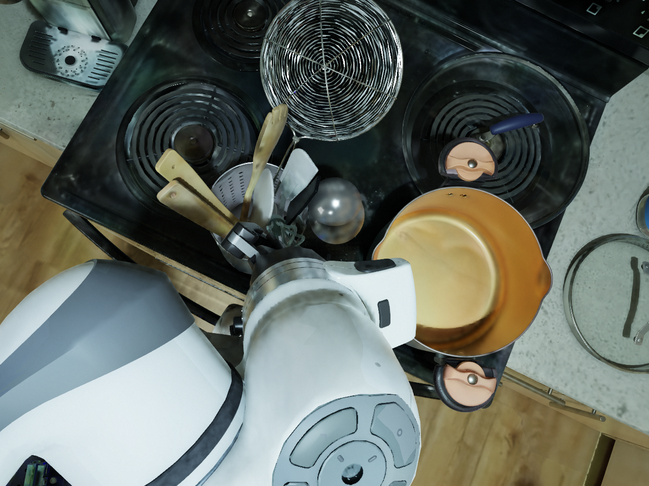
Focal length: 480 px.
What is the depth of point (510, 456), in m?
1.623
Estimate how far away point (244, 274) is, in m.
0.740
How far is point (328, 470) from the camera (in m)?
0.203
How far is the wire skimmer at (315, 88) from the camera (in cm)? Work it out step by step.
True span ≈ 14.8 cm
Endpoints: (265, 94), (402, 78)
Apparent span = √((402 - 265)² + (94 - 78)²) = 138 px
Depth = focal length · true span / apparent span = 480 · 14.8 / 138 = 51.5 cm
